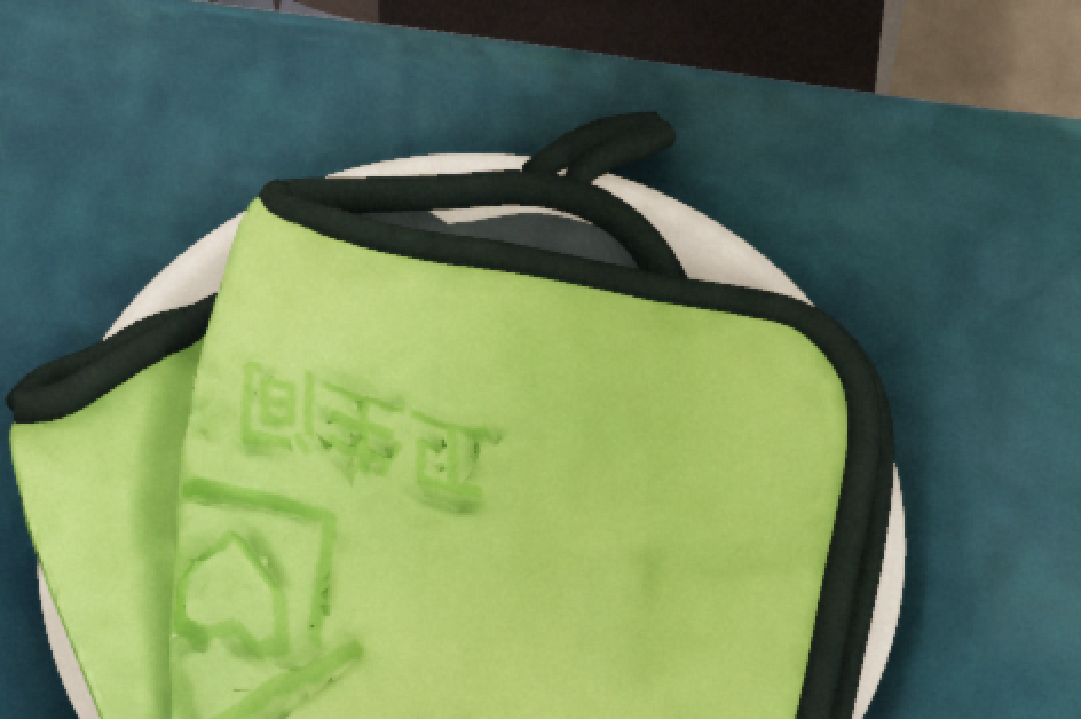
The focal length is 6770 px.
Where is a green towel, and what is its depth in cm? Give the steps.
Position in the image: (424, 520)
Edge pixels: (43, 576), (890, 416)
Size in the image = √((890 - 43)² + (576 - 416)²) = 862 px
True size ≈ 20.5 cm
Depth = focal length × true size / size in the image = 6770 × 20.5 / 862 = 161.0 cm
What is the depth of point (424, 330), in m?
1.630
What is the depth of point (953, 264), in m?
1.661
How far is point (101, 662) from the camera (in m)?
1.597
